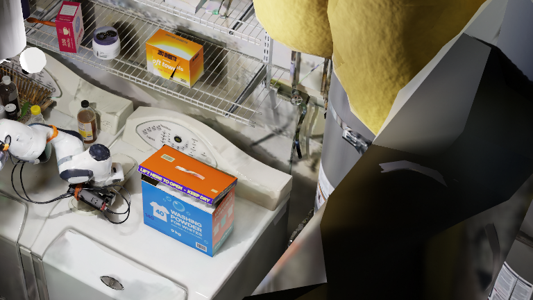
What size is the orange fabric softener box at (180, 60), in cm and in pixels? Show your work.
True size ≈ 22.2 cm
Opposite edges: (145, 47), (203, 70)
Size in pixels = √((203 - 145)² + (70 - 47)²) = 62 px
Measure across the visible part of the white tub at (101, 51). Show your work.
True size ≈ 9.7 cm
Opposite edges: (93, 49), (119, 47)
Size in pixels = √((119 - 93)² + (49 - 47)²) = 26 px
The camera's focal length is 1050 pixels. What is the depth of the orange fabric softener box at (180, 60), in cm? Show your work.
Depth = focal length · true size / size in pixels = 1050 · 22.2 / 62 = 376.0 cm
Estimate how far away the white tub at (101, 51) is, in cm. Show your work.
Depth = focal length · true size / size in pixels = 1050 · 9.7 / 26 = 391.7 cm
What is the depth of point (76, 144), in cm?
348.6
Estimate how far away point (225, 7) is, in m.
3.44
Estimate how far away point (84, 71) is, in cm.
441.9
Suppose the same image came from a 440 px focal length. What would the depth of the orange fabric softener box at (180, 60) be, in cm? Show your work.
Depth = focal length · true size / size in pixels = 440 · 22.2 / 62 = 157.5 cm
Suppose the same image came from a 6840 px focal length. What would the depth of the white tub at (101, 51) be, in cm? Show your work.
Depth = focal length · true size / size in pixels = 6840 · 9.7 / 26 = 2551.8 cm
